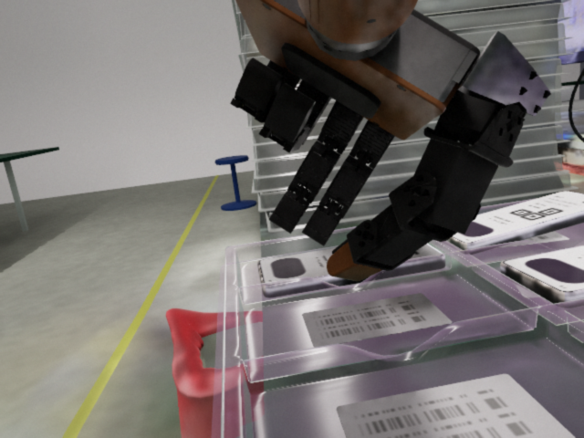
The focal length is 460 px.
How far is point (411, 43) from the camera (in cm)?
21.7
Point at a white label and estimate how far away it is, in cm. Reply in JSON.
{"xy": [380, 324], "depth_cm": 26.9}
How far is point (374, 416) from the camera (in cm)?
19.3
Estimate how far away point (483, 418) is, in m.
0.18
